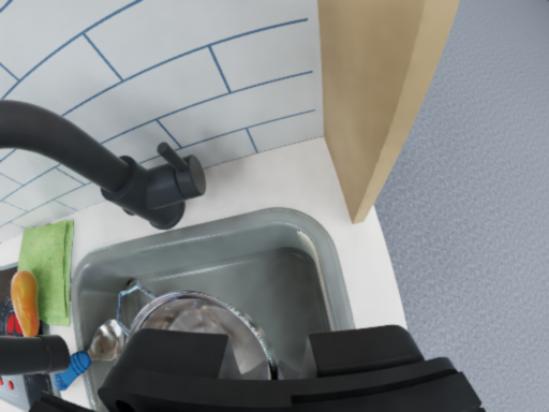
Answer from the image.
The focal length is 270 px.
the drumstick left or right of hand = left
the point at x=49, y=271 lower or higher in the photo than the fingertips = higher
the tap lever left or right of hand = left
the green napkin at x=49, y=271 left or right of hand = left
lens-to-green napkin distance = 21 centimetres
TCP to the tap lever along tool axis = 6 centimetres
